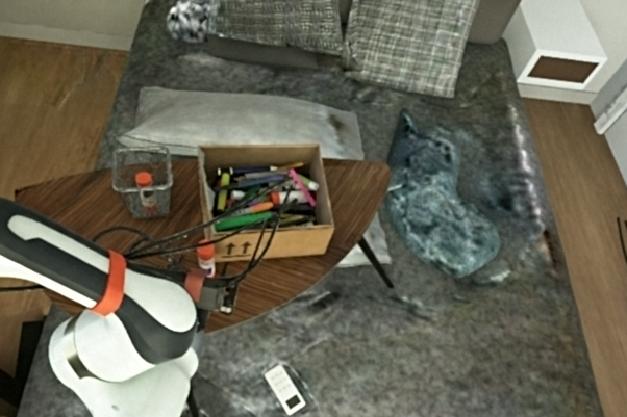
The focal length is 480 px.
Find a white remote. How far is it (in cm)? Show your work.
Position in the image: (289, 401)
Edges: (271, 369), (297, 409)
Span in pixels = √((297 - 271)² + (409 - 369)²) = 48 px
Physical span ≈ 12.7 cm
Distance = focal length · physical span / span in pixels = 480 · 12.7 / 48 = 127.0 cm
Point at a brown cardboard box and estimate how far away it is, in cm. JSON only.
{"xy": [317, 239], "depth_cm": 89.1}
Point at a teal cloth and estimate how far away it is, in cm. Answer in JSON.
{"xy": [420, 196], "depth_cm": 162.4}
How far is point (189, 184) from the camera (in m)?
0.98
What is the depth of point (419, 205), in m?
1.61
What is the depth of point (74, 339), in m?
0.53
